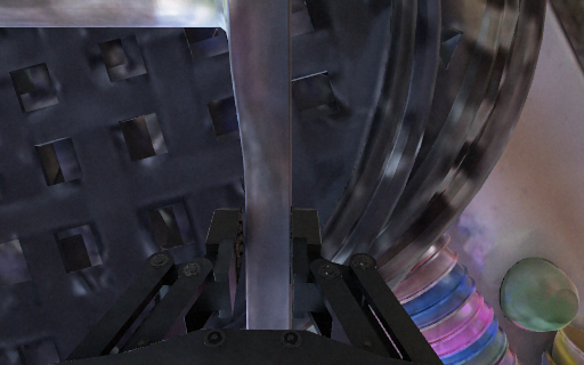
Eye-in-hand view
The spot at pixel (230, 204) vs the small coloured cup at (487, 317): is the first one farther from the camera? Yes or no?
No
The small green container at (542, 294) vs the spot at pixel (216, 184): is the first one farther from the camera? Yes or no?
Yes
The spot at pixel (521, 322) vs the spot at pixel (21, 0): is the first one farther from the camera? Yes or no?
Yes
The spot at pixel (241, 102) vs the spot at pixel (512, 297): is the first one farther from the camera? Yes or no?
No
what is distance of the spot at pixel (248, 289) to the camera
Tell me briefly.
Estimated at 14.7 cm.
